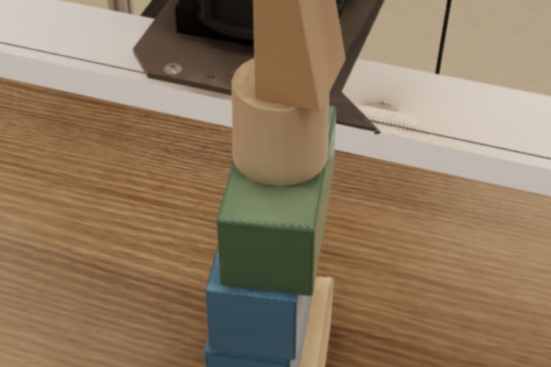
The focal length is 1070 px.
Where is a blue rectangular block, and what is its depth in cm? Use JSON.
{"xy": [234, 314], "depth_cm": 34.7}
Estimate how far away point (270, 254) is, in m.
0.329
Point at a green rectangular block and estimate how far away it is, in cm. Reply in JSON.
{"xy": [269, 242], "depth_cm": 32.6}
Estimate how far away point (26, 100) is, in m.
0.563
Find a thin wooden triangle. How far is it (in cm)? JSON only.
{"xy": [310, 14], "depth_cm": 29.9}
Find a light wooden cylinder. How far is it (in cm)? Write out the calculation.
Pixel: (275, 130)
Edges: (232, 122), (328, 122)
Size in the image = 328 − 232 = 96 px
Physical size ≈ 2.9 cm
Depth = focal length × physical size / size in the image = 1070 × 2.9 / 96 = 32.3 cm
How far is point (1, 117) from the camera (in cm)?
55.3
